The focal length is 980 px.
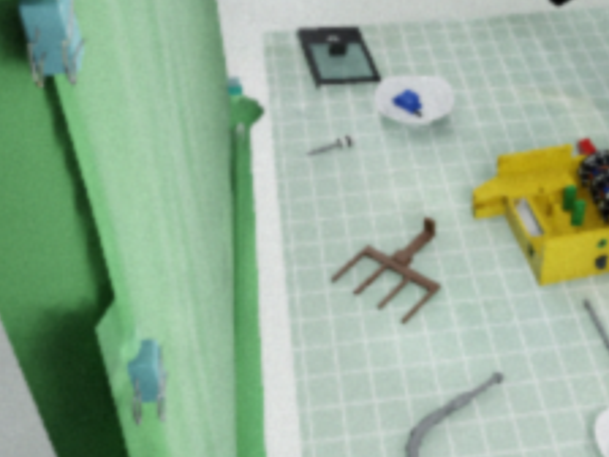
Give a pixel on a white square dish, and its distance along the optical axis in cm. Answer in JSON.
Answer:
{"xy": [439, 88], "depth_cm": 160.2}

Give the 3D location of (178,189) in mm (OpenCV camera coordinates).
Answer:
(-99, -31, 803)

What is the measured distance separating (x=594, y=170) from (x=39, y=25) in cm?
110.2

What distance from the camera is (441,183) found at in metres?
1.46

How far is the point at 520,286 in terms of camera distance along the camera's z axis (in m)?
1.29

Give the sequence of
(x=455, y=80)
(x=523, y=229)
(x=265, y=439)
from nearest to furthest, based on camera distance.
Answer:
1. (x=265, y=439)
2. (x=523, y=229)
3. (x=455, y=80)

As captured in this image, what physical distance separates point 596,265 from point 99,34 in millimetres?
908

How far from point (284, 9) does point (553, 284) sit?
83.8 centimetres

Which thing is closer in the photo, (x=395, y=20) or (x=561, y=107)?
(x=561, y=107)

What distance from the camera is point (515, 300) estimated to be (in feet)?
4.18

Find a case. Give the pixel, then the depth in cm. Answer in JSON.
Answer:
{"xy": [517, 194], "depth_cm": 136.7}

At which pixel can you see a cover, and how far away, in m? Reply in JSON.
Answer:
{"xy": [341, 53], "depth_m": 1.714}

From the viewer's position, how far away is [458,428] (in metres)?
1.13

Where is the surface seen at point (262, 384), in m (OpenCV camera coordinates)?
(-0.049, 0.189, 1.202)

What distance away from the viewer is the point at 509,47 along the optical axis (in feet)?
5.66

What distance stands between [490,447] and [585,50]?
34.41 inches

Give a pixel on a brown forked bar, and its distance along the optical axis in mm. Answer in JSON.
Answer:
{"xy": [406, 259], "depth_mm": 1326}

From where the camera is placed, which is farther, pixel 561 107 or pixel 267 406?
pixel 561 107

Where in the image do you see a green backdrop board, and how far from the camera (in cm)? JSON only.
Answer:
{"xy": [118, 319], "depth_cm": 53.9}

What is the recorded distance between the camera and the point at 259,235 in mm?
1404

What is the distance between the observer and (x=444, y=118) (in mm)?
1581

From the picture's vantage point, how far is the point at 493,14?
1813 mm
